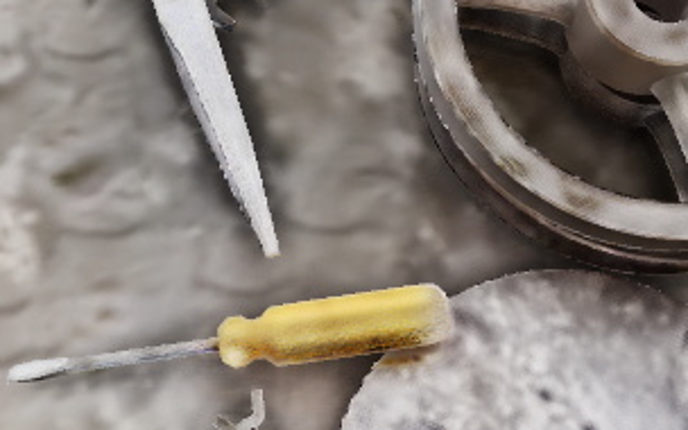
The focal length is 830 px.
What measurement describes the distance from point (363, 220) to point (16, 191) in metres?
0.108

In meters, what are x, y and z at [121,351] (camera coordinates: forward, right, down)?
(0.239, -0.064, 0.039)

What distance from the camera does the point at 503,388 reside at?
240mm

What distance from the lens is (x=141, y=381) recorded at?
9.48 inches

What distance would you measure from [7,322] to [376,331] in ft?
0.357

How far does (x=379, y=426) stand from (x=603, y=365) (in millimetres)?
71

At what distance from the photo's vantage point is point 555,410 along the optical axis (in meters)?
0.241

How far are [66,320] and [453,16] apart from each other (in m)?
0.146

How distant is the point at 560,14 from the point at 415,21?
45mm

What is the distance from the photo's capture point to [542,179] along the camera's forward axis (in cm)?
23.3

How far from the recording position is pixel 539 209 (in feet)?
0.800

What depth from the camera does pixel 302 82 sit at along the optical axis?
27.6 centimetres

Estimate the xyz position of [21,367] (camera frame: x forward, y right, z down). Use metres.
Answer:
(0.239, -0.093, 0.044)

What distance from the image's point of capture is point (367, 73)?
0.280 m

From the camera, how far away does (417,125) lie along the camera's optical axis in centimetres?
27.4

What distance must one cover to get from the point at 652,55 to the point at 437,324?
9.9 cm

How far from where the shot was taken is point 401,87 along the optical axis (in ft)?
0.915

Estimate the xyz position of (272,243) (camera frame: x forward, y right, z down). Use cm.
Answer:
(24.8, -2.1, 0.8)
